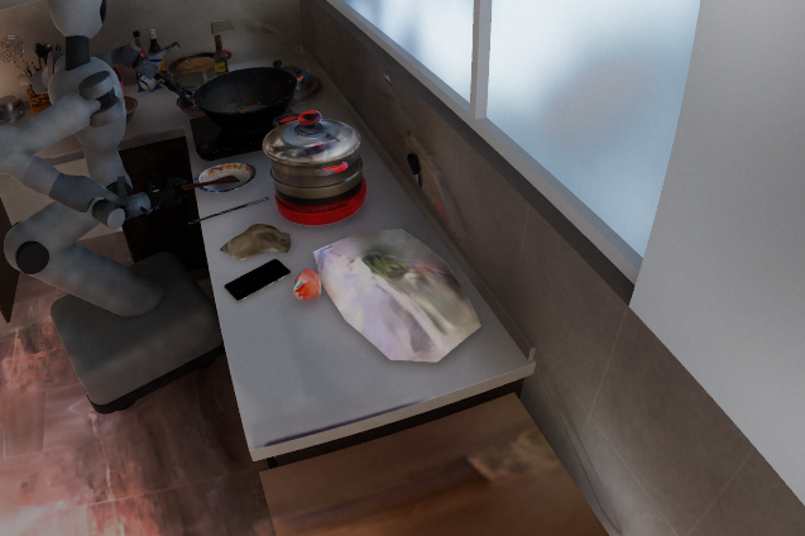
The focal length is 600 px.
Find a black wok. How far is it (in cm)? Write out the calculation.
Position in the image: (250, 89)
Edges: (181, 100), (291, 100)
Size in pixels = 291 - 181 = 110 px
Real size ~ 36.2 cm
Distance = focal length * real size / size in pixels = 600 * 36.2 / 110 = 197.5 cm
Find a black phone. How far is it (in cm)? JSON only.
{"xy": [266, 276], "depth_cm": 142.9}
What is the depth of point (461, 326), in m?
1.238
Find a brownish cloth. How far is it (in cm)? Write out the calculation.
Position in the image: (258, 244)
Edges: (222, 246), (289, 235)
Size in pixels = sqrt((289 - 222)**2 + (246 - 235)**2) = 68 px
Real size ~ 17.7 cm
Distance = focal length * real size / size in pixels = 600 * 17.7 / 68 = 156.2 cm
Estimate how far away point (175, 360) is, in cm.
202.6
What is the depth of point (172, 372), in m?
2.033
